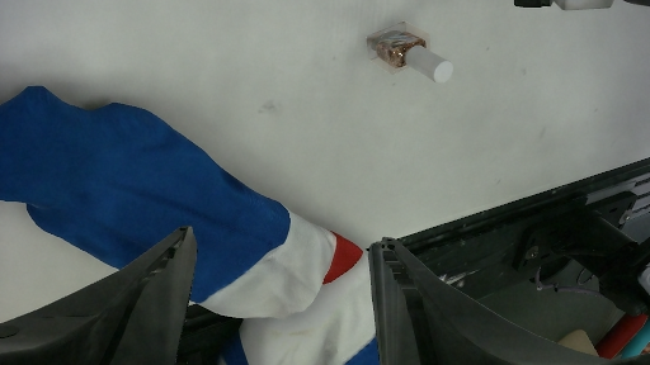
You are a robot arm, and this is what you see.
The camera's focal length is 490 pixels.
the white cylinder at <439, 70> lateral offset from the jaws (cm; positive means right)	+8.4
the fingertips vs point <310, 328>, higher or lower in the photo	higher
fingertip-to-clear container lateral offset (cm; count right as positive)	+5.8
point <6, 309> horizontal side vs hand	left
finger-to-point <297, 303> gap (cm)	25.7
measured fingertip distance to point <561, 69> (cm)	41.8
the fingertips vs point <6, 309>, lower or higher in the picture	higher
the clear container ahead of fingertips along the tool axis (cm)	20.6
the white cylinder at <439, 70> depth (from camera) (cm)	30.5
